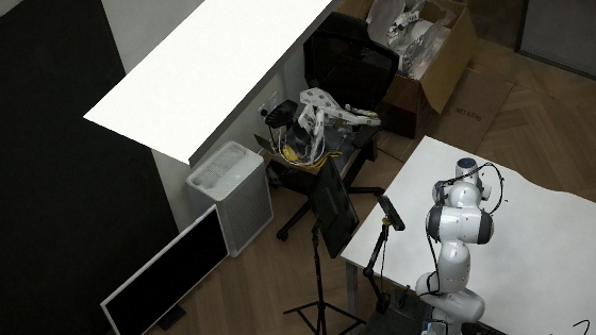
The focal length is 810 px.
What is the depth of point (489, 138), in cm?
483.9
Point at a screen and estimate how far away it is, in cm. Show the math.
Position in the image: (163, 292)
Endpoints: (115, 333), (224, 237)
Apparent size = sqrt((224 - 115)^2 + (333 - 237)^2) = 145 px
Actual size: about 71.1 cm
Depth = focal length * actual size / apparent size = 810 * 71.1 / 145 = 397.2 cm
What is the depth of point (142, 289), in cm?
375.7
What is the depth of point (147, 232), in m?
4.077
